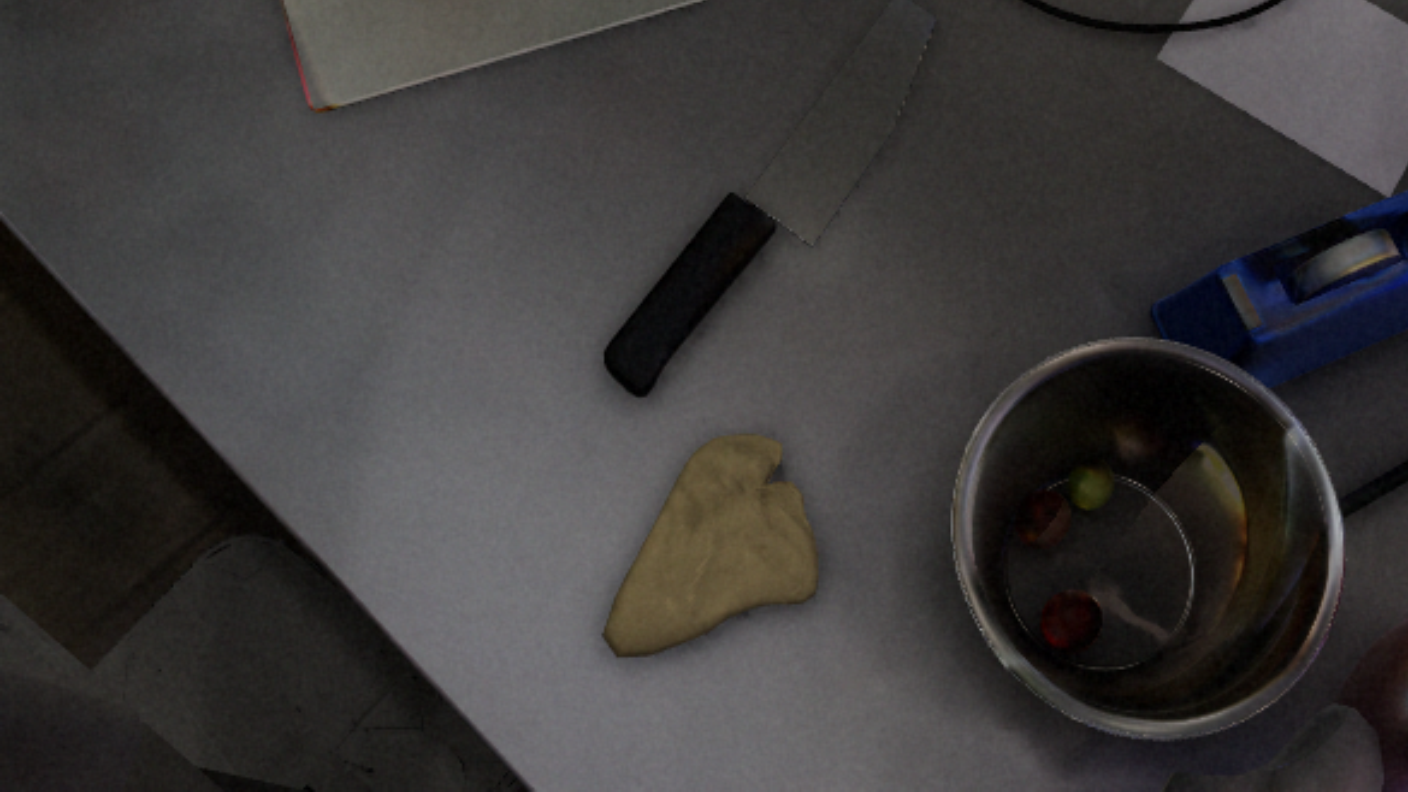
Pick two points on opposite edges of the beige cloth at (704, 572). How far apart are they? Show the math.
True size ≈ 7.2 cm
Endpoints: (674, 483), (722, 623)
Size in pixels = √((722 − 674)² + (623 − 483)²) = 148 px
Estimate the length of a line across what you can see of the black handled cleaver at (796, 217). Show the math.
True size ≈ 4.6 cm
Endpoints: (755, 183), (820, 237)
Size in pixels = √((820 − 755)² + (237 − 183)²) = 85 px
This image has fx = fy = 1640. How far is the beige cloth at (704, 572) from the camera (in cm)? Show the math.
Depth = focal length × true size ÷ size in pixels = 1640 × 7.2 ÷ 148 = 79.8 cm
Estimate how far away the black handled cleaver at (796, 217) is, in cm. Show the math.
Depth = focal length × true size ÷ size in pixels = 1640 × 4.6 ÷ 85 = 88.8 cm
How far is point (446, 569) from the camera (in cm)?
78.7
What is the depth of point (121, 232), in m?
0.823
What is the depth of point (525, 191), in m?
0.857
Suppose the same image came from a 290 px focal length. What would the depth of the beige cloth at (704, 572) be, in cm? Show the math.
Depth = focal length × true size ÷ size in pixels = 290 × 7.2 ÷ 148 = 14.1 cm
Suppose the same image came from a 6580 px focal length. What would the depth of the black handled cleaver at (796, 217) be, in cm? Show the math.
Depth = focal length × true size ÷ size in pixels = 6580 × 4.6 ÷ 85 = 356.1 cm
